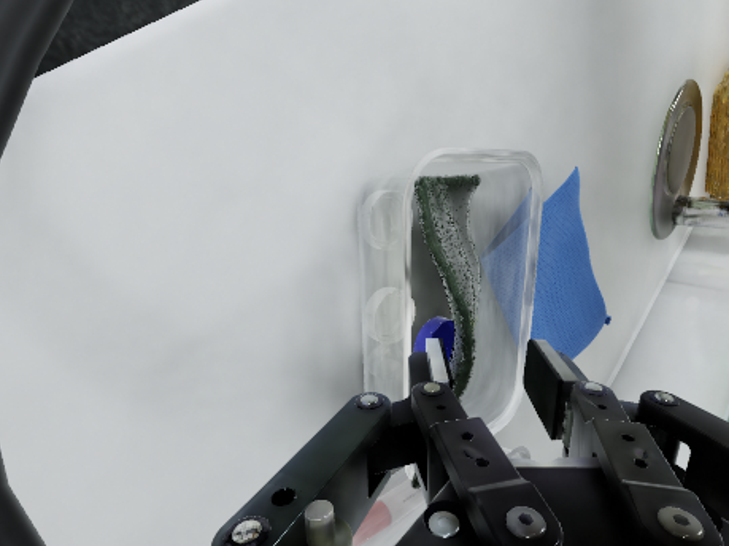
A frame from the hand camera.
From the viewpoint of this photo, the dark green cloth at pixel [447, 200] is 22.2 centimeters away.
Along the camera's viewing axis, the surface at [173, 238] is 17.3 centimeters out.
The nearer to the camera, of the surface at [37, 354] and the surface at [212, 469], is the surface at [37, 354].
The camera depth at the surface at [415, 97] is 23.9 centimeters.
Measured from the camera, the farther of the surface at [696, 43] and the surface at [499, 107] is the surface at [696, 43].
